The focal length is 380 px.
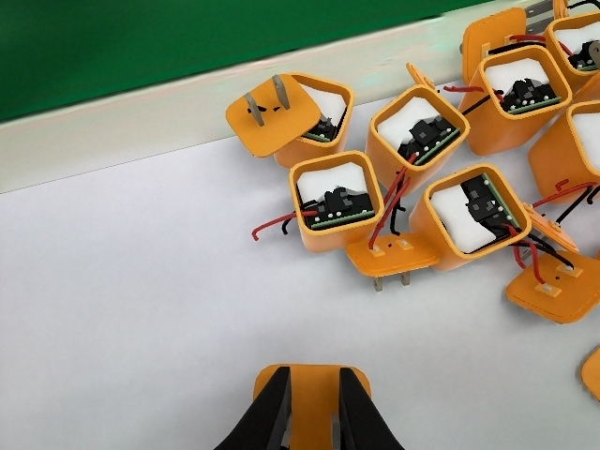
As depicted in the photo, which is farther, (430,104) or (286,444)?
(430,104)

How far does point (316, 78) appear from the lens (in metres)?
0.163

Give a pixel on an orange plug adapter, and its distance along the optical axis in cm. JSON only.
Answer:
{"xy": [323, 196], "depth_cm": 15.0}

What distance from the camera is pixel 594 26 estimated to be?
0.168 meters

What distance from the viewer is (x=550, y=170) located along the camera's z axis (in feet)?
0.549

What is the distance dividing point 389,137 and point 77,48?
0.204 meters

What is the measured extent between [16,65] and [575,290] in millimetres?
317

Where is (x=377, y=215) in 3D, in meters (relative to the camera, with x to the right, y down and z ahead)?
(0.029, -0.004, 0.144)

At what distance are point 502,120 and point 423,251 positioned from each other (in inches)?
2.51

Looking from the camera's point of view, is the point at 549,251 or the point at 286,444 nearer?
the point at 286,444

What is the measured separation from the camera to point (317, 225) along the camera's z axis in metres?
0.145

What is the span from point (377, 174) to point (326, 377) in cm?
10.2

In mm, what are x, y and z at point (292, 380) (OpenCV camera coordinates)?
(-2, 44, 107)

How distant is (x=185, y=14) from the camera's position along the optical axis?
0.784 feet

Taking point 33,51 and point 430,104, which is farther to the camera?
point 33,51

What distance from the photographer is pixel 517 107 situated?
0.159 meters

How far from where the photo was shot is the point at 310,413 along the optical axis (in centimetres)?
10.4

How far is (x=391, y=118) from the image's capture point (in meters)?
0.159
